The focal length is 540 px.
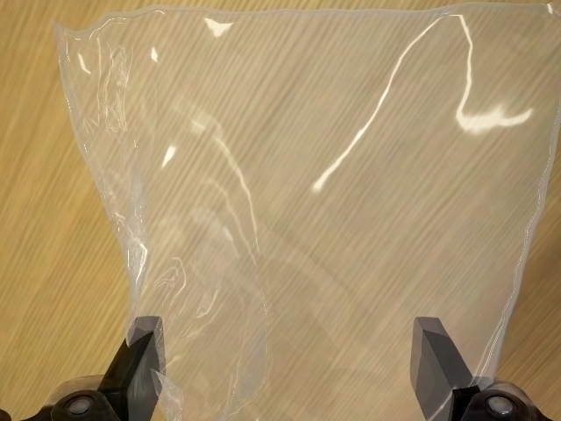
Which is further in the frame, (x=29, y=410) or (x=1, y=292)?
(x=29, y=410)

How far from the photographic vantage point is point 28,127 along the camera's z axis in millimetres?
355

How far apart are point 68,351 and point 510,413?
0.37 meters

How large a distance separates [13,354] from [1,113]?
183 millimetres

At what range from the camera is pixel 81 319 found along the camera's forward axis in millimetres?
399

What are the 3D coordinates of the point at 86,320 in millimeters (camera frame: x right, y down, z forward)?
(-144, 81, 399)

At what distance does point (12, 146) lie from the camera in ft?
1.18

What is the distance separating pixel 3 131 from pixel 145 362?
0.28 m

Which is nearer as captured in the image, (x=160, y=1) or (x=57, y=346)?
(x=160, y=1)

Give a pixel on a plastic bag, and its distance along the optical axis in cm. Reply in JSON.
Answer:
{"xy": [333, 146], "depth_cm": 11.1}

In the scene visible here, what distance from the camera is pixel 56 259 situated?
38.4 cm

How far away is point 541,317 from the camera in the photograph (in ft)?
1.27

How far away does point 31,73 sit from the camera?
0.34m

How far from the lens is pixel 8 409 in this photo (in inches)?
16.74

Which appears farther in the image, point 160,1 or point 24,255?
point 24,255

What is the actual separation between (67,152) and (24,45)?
0.232 feet

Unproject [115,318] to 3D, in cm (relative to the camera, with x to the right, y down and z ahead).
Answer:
(-12.2, 8.0, 39.8)

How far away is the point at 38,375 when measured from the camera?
415 mm
